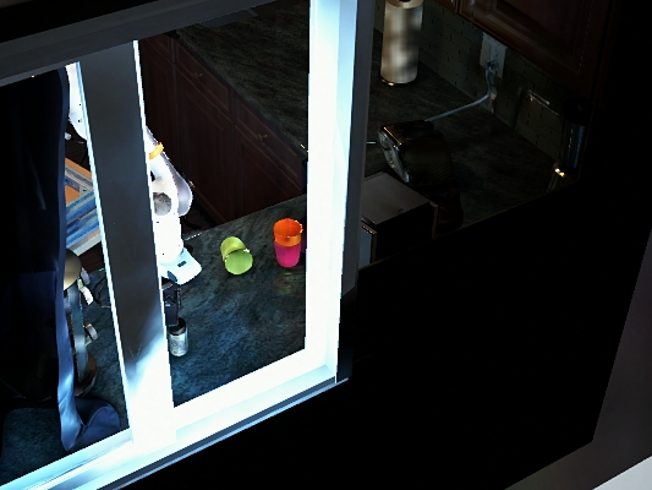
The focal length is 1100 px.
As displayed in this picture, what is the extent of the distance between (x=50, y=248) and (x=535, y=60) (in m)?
1.332

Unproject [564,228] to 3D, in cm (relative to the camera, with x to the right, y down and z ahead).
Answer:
(61.7, -4.3, 285.3)

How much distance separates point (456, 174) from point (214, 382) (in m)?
1.078

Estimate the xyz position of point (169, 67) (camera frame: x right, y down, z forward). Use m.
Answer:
(-0.595, -0.671, 4.162)

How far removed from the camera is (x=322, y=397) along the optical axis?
2492 millimetres

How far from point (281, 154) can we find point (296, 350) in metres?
1.055

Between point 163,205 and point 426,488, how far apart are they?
4.444 ft

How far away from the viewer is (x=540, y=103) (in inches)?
130.17

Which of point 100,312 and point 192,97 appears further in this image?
point 192,97

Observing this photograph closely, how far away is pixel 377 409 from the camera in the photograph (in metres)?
2.865

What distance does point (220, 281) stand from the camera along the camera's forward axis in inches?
113.07

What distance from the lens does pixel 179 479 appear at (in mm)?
2560

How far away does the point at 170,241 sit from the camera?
2.409m

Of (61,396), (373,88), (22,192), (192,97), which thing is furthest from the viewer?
(192,97)

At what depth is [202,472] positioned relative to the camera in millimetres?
2594

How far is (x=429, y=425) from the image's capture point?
10.042ft

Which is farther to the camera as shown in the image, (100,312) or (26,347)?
(100,312)
